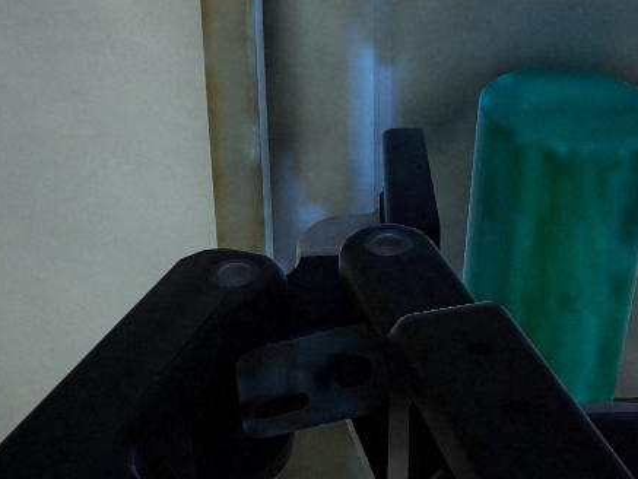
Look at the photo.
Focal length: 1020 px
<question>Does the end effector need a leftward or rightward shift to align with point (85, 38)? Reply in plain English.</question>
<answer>Compared with the jaws, point (85, 38) is off to the left.</answer>
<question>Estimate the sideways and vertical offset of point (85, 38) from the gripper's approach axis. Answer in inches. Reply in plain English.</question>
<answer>The alignment correction needed for point (85, 38) in the tool frame is 3.4 inches to the left and 0.6 inches up.</answer>
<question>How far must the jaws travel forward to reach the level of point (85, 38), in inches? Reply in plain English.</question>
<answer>In the gripper's forward direction, the gap from the tips to point (85, 38) measures 1.3 inches.</answer>
